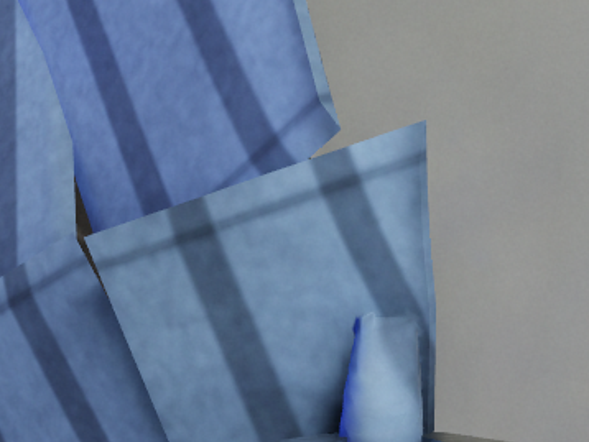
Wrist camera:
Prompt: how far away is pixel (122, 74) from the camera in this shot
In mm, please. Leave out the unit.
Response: 206

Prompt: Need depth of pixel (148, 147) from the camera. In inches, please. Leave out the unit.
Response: 7.7

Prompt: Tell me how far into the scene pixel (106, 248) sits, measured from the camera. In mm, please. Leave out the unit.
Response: 178

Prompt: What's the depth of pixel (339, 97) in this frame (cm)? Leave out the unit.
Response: 116.9

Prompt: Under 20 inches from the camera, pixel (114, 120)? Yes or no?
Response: yes

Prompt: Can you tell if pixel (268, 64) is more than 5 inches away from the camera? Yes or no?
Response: yes

